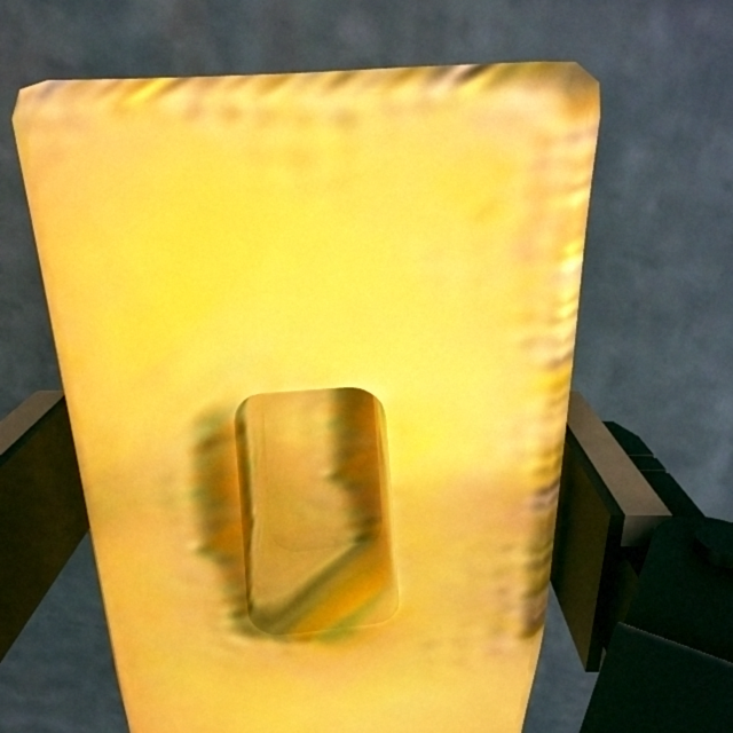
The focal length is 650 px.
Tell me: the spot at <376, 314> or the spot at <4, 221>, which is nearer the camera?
the spot at <376, 314>
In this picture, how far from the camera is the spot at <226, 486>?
0.086 metres
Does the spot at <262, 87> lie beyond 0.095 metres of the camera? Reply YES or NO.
NO
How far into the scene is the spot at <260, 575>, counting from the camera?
0.101 metres
